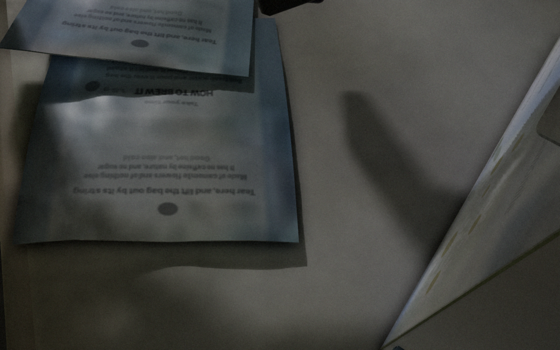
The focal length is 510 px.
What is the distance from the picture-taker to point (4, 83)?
14.6 centimetres

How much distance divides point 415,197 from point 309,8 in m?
0.073

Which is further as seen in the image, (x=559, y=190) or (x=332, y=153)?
(x=332, y=153)

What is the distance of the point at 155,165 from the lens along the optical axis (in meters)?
0.132

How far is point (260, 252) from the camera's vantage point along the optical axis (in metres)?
0.129

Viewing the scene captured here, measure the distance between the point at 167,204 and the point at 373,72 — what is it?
7.6cm

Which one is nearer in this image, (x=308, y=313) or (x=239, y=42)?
(x=308, y=313)

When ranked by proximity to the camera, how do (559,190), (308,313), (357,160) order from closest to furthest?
(559,190), (308,313), (357,160)

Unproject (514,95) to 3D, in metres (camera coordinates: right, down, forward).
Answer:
(0.073, -0.025, 0.158)

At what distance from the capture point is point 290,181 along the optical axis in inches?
5.30

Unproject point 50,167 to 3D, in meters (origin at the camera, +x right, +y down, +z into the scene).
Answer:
(-0.059, -0.002, 0.129)

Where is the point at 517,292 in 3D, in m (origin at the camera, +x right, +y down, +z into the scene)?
(0.032, 0.016, 0.068)

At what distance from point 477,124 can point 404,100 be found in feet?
0.075

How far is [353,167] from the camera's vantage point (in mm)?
142

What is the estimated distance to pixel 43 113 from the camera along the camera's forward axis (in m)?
0.137

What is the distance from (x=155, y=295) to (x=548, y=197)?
0.090 metres

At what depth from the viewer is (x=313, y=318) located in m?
0.123

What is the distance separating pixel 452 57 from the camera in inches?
6.43

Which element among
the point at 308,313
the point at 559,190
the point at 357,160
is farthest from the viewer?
the point at 357,160

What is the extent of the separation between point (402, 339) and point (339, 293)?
23 millimetres

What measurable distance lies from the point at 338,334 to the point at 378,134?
0.192 feet

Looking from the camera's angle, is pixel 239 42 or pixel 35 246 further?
pixel 239 42

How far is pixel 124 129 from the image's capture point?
136 mm
